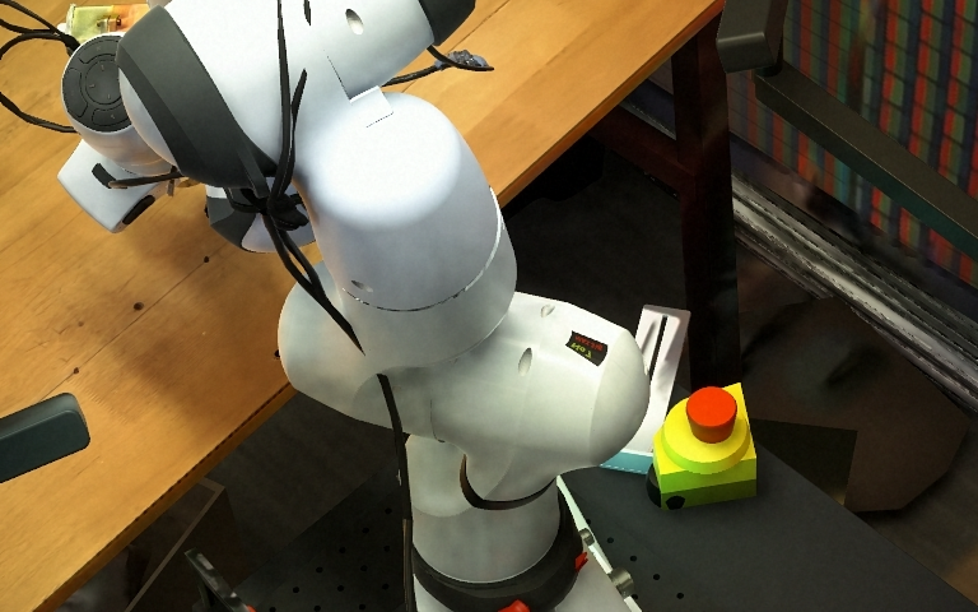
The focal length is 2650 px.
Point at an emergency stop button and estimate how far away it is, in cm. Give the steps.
Location: (698, 440)
Endpoints: (653, 454), (752, 438)
Apparent size = sqrt((752 - 653)**2 + (454 - 438)**2) = 100 px
Actual size ~ 8.0 cm
Distance from the camera = focal length * actual size / apparent size = 2650 * 8.0 / 100 = 212.0 cm
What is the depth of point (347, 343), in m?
1.696
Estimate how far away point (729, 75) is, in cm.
306.6
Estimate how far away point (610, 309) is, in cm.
321.7
